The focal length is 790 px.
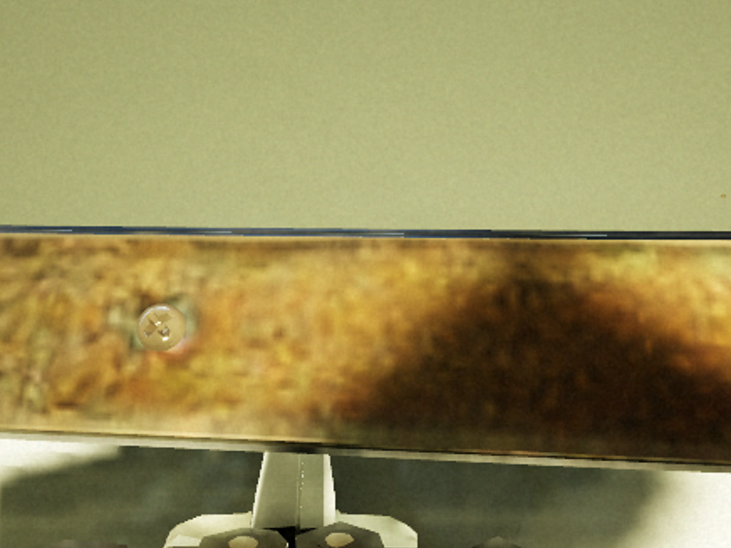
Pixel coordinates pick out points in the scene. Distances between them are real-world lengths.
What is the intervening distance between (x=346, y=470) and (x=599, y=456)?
7.8 cm

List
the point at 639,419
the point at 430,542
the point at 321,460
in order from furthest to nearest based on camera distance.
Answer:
the point at 430,542 → the point at 321,460 → the point at 639,419

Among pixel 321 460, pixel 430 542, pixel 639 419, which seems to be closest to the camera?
pixel 639 419

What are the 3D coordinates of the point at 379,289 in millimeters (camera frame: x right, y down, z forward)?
(2, 2, 117)

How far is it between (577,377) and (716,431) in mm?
19

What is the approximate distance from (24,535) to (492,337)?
4.83 inches

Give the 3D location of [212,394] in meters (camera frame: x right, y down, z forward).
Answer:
(-0.022, 0.017, 0.113)

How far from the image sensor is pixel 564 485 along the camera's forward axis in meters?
0.169

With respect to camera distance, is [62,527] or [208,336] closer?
[208,336]

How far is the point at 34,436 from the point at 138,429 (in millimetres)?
18

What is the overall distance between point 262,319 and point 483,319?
32mm

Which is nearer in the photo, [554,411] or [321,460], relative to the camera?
[554,411]

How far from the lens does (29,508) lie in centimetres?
17.5

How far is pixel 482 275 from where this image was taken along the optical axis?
11.7 centimetres

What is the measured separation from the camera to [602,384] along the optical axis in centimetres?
10.9

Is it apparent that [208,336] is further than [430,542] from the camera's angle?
No

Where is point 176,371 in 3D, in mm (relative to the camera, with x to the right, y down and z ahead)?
(-28, 14, 114)

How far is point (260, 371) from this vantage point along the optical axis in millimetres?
113

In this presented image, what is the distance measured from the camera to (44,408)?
0.113 m

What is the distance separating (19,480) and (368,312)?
110mm

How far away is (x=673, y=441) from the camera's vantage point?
10.6 cm

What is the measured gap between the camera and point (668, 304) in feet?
0.371

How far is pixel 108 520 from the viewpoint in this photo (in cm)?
17.3
